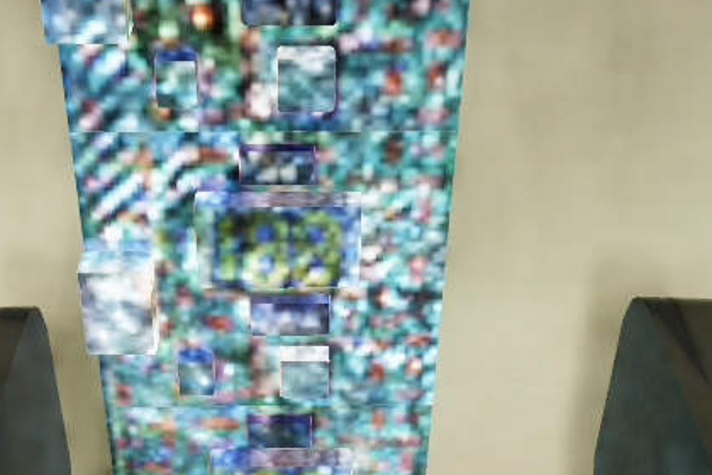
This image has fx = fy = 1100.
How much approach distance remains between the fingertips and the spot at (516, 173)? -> 1.3 centimeters.
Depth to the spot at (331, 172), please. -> 8.9 centimeters.
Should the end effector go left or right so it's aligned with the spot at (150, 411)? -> Left.
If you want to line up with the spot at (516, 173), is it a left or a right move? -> Right.
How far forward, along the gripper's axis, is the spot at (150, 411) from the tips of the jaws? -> 1.0 centimeters.
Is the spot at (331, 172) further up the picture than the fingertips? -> Yes.
